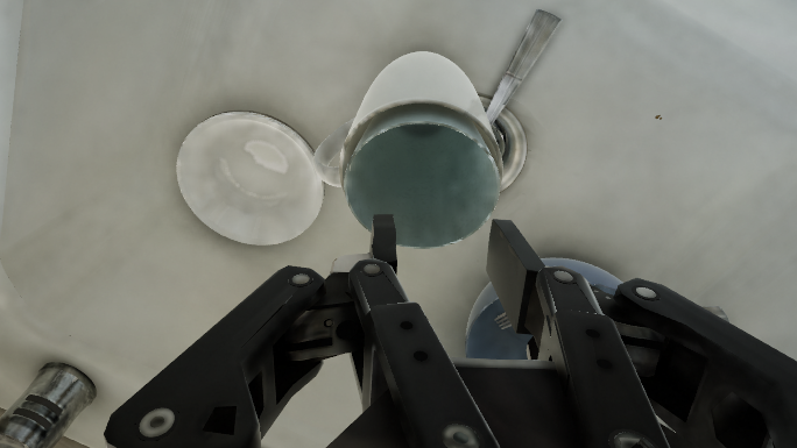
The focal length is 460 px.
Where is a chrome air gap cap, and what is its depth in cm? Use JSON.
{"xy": [36, 436], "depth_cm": 30.2}
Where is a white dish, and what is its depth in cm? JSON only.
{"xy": [242, 199], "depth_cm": 46.6}
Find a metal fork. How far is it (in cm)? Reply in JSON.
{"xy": [529, 54], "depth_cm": 37.0}
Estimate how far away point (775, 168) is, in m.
0.38
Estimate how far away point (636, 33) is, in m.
0.35
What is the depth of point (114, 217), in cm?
40.8
